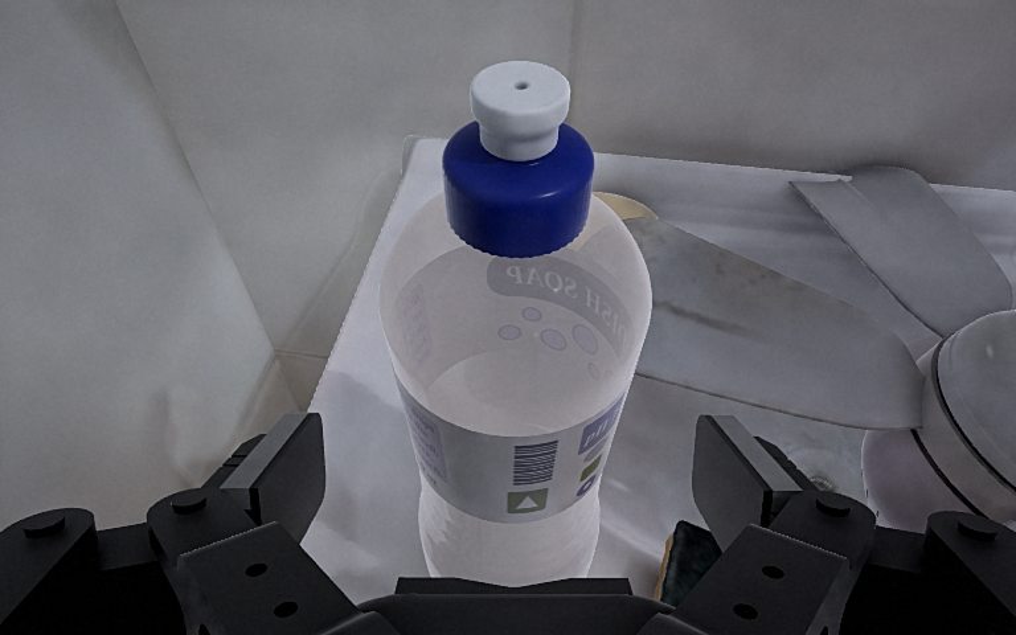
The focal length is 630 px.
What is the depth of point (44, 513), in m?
0.09
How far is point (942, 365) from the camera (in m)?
0.24
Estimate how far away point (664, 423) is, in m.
0.36
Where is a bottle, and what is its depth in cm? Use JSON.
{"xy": [521, 420], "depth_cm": 12.1}
